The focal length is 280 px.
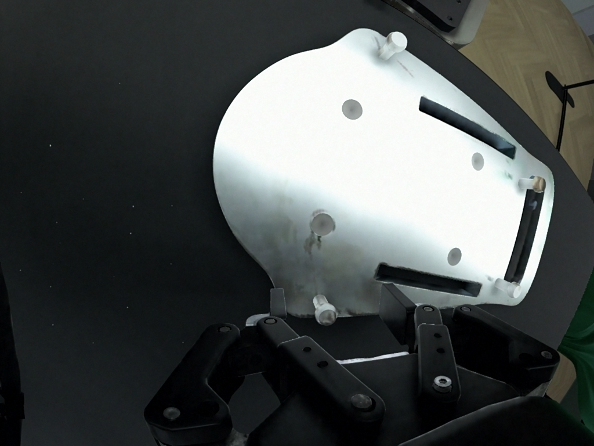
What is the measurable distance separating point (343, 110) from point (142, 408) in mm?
287

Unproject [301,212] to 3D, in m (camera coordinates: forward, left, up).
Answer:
(0.161, -0.003, 0.006)

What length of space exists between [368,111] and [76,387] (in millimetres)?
338

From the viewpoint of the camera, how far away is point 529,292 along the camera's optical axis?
221 millimetres

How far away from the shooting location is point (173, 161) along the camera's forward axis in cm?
16.8

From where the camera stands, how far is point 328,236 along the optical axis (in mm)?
164

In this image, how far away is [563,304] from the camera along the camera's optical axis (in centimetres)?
23.6

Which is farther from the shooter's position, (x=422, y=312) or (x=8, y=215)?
(x=8, y=215)

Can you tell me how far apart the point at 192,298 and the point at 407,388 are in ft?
0.502

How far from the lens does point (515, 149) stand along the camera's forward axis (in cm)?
17.3

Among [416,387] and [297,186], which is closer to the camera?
[416,387]

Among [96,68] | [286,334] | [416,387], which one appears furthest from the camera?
[96,68]

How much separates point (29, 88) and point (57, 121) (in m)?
0.054

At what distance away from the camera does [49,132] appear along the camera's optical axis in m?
0.151

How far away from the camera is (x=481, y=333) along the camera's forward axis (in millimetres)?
105

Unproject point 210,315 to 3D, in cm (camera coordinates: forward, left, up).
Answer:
(18.5, 6.0, -6.4)

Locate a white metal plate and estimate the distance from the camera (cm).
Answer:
[359, 135], 15.8 cm

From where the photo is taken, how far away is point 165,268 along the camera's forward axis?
17.7cm
